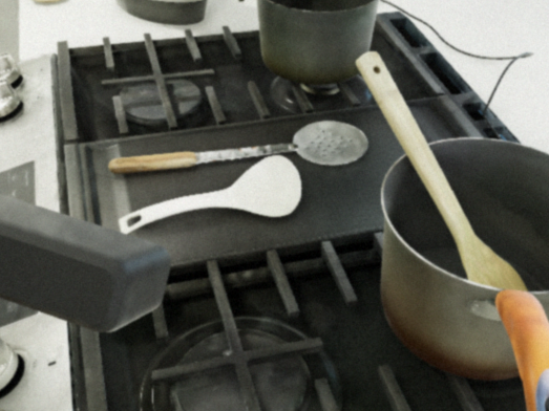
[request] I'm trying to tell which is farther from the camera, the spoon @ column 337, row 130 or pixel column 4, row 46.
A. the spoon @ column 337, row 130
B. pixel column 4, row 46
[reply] B
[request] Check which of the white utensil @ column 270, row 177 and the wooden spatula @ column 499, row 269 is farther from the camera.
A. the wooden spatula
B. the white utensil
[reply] B
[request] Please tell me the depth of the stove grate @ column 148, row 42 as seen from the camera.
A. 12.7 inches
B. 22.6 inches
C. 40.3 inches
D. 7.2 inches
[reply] C
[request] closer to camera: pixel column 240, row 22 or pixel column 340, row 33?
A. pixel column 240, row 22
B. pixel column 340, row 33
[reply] B
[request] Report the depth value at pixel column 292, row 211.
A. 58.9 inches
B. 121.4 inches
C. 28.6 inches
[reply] C
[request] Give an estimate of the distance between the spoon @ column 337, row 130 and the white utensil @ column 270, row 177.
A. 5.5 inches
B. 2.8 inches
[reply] A
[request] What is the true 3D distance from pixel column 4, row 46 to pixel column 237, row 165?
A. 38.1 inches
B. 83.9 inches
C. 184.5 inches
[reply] A
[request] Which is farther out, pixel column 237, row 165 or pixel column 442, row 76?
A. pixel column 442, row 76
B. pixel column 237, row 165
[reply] A
